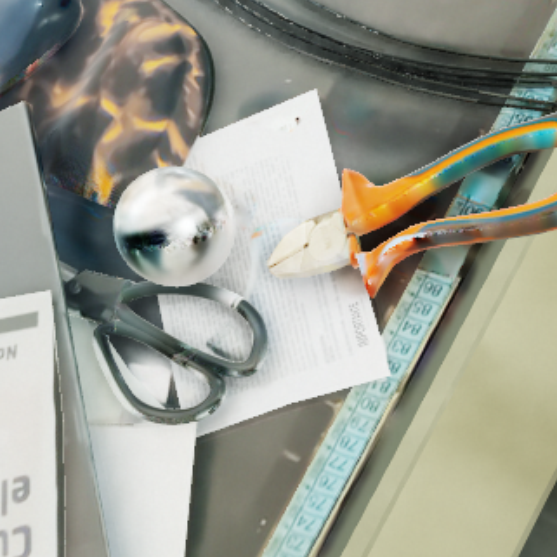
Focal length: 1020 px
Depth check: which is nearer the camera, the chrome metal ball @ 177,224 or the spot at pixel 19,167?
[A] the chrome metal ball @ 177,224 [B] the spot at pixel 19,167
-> A
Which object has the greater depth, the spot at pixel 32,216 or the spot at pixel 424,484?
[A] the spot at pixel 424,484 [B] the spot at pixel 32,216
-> A
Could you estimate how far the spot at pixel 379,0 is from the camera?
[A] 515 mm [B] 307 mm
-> A
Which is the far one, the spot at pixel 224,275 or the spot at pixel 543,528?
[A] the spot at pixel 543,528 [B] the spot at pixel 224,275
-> A
